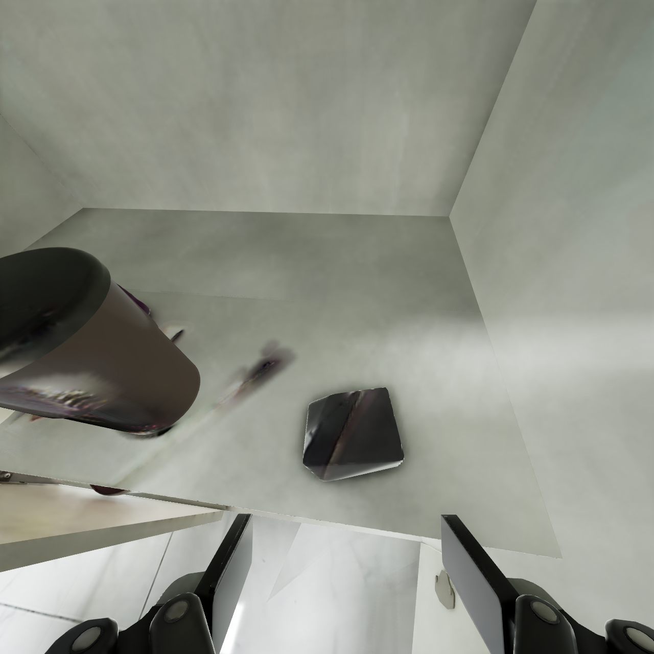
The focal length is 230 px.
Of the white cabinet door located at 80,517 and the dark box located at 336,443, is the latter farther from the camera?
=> No.
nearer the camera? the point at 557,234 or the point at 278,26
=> The point at 557,234.
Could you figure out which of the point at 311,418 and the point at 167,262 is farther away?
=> The point at 167,262.
